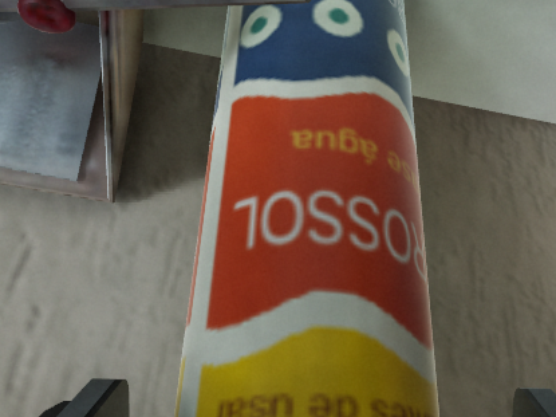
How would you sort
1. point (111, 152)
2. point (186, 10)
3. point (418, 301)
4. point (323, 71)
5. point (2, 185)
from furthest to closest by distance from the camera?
point (186, 10) > point (2, 185) > point (111, 152) > point (323, 71) > point (418, 301)

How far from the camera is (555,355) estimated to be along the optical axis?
21.7 centimetres

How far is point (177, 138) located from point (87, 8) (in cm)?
9.7

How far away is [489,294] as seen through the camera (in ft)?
0.740

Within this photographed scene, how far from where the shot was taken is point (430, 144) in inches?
10.16

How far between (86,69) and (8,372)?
0.103 metres

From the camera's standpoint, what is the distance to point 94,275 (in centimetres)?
20.1

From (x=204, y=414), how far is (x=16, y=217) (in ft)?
0.371

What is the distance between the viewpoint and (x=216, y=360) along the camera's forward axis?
127mm

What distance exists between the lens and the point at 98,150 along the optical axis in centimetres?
21.7

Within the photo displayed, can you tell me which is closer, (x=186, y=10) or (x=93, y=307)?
(x=93, y=307)

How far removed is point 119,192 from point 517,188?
6.10 inches

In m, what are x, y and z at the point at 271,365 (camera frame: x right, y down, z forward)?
(-0.001, 0.029, 0.120)

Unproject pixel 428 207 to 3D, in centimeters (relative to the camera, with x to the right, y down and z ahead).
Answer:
(5.7, -0.1, 24.1)

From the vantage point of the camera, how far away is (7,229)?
0.204 m

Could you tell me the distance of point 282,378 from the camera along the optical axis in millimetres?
118

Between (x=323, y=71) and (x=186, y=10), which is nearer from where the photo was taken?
(x=323, y=71)
